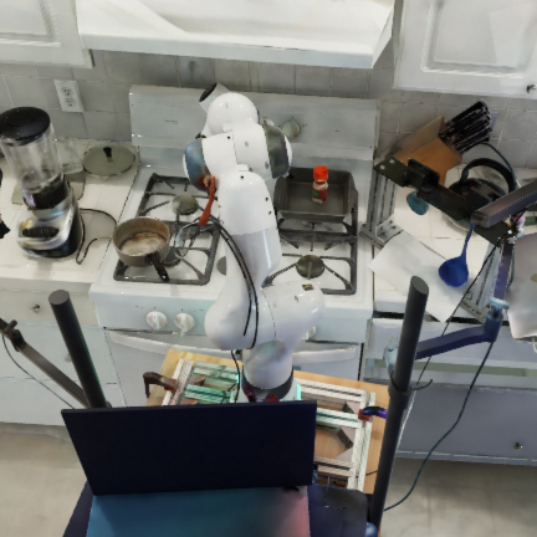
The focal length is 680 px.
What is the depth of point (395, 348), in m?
1.156
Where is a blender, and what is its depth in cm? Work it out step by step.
Location: (52, 243)
Edges: (16, 240), (80, 217)
Apparent span = √((80 - 16)² + (240 - 217)²) = 68 px
Actual span ≈ 17.8 cm
Depth = focal length × actual span / apparent span = 680 × 17.8 / 68 = 178.0 cm
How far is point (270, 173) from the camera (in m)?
1.358
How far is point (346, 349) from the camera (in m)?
1.908
